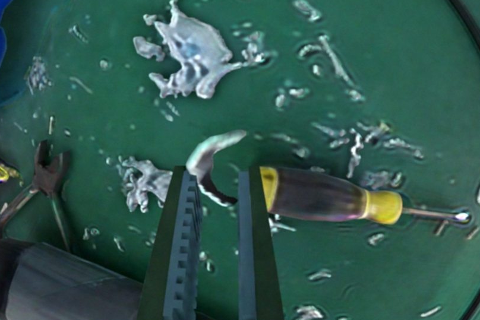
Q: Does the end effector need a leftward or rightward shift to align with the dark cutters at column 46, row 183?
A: Left.
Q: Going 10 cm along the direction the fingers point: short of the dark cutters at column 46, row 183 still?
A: No.
